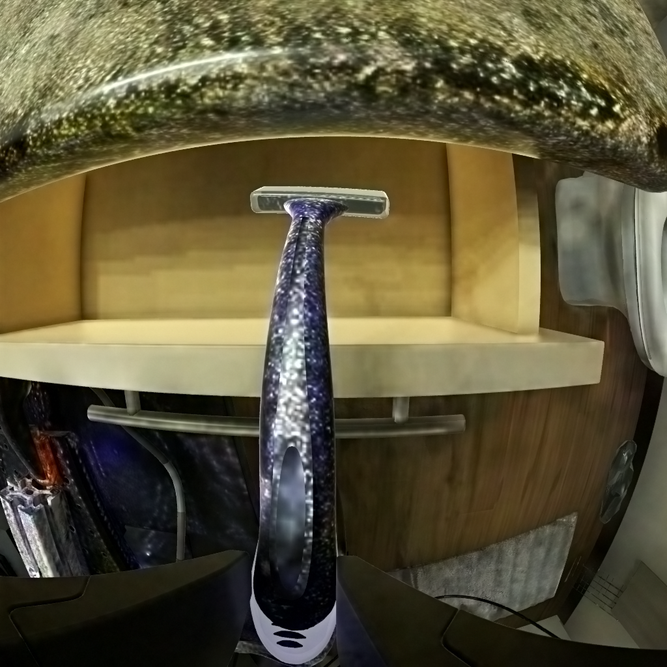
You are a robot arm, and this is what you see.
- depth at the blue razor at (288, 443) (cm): 6
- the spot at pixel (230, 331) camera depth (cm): 15
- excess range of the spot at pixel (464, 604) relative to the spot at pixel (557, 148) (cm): 99
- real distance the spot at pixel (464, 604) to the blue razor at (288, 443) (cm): 165
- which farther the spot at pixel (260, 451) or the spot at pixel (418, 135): spot at pixel (418, 135)
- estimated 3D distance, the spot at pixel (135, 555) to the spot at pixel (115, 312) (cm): 20
